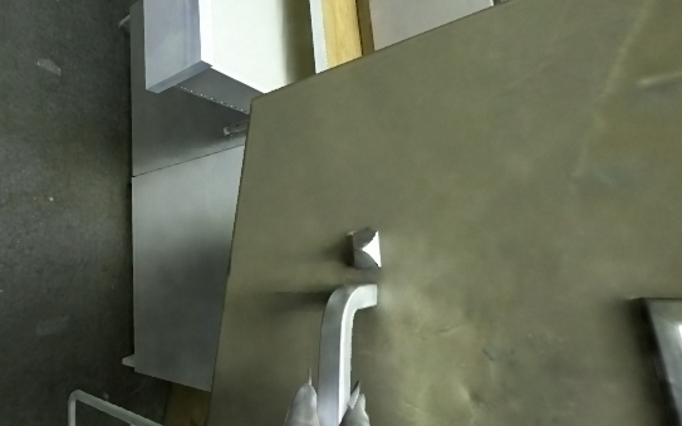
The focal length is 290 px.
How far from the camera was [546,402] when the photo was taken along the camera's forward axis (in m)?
0.094

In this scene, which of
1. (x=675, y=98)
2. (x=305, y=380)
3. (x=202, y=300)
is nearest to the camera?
(x=675, y=98)

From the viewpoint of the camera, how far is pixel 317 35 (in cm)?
58.2

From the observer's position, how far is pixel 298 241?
158mm

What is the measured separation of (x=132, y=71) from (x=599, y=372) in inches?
51.58

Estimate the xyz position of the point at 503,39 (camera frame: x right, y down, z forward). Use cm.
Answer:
(7.3, -7.9, 12.4)

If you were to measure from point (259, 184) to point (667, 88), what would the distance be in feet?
0.612

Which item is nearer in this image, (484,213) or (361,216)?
(484,213)

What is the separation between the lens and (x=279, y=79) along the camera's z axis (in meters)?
0.651

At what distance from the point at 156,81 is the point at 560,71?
47.6cm

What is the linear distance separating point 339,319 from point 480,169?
0.266 feet

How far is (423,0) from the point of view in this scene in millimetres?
629

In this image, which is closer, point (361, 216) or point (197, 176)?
point (361, 216)

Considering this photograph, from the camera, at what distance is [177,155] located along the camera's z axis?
0.857m

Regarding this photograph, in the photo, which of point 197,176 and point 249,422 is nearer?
point 249,422

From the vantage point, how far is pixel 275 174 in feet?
0.583

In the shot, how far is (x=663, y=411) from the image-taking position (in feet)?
0.267

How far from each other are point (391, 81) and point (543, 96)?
0.071 metres

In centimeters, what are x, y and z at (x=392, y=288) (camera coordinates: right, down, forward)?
(2.2, 3.1, 12.7)

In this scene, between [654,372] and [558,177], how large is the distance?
0.062 meters

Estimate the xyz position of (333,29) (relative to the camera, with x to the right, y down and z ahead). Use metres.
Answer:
(-0.017, -0.404, 0.611)

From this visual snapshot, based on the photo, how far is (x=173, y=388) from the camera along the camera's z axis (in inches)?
45.27

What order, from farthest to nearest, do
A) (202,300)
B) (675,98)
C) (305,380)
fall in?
(202,300)
(305,380)
(675,98)
